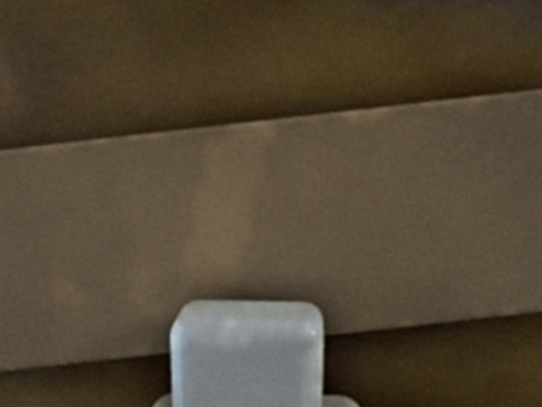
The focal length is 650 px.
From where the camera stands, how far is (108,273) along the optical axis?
2.83 inches

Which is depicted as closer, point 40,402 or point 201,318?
point 201,318

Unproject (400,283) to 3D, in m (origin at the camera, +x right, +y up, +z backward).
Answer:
(0.014, -0.009, -0.070)

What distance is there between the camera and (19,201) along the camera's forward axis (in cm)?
7.2

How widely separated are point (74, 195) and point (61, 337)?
1.6cm

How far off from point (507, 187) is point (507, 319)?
0.023m

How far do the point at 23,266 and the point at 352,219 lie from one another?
36 millimetres

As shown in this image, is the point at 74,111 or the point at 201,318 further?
the point at 74,111

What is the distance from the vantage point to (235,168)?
0.070 metres

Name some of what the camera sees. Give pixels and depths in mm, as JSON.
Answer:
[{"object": "block", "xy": [399, 187], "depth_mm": 69}]

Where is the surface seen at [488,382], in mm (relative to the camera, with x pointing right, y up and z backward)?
(29, -24, -84)

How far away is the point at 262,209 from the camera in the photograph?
7.0cm

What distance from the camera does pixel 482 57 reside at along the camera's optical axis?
3.24 inches

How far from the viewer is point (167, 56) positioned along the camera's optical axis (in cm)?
8.5

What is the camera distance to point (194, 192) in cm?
7.1

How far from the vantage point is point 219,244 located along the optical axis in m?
0.071
